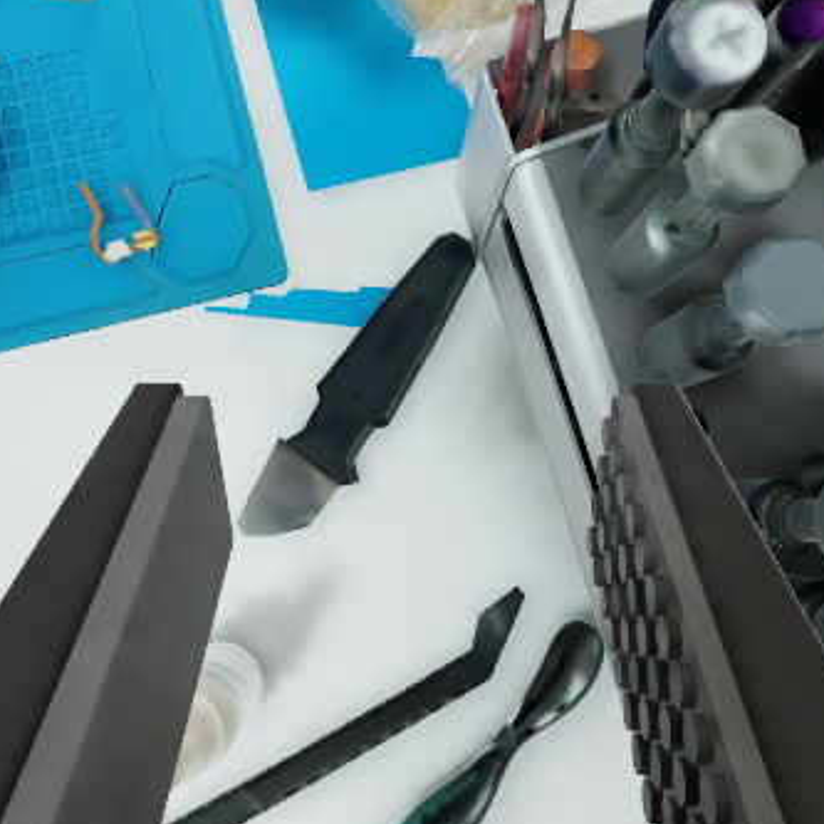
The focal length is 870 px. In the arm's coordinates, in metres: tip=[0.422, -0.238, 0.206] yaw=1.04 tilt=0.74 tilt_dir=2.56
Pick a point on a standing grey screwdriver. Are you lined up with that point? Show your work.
Standing grey screwdriver: at (723, 48)
Going straight down, the gripper lands at: (390, 492)
Gap right in the image: about 0.052 m
Gap up in the image: about 0.070 m
Image right, in the arm's axes = (cos(yaw), sin(yaw)) = (cos(1.04), sin(1.04)) = (0.506, 0.862)
Image up, in the arm's axes = (-sin(yaw), cos(yaw)) = (-0.862, 0.506)
Move = gap right * image right + gap up * image up = 0.052 * (0.506, 0.862) + 0.070 * (-0.862, 0.506) = (-0.034, 0.080) m
Target = tip + move = (0.422, -0.238) + (-0.034, 0.080) = (0.388, -0.158) m
Distance to move = sqrt((-0.034)^2 + 0.080^2) = 0.087 m
Lined up (within 0.02 m)? 0.087 >= 0.02, so no
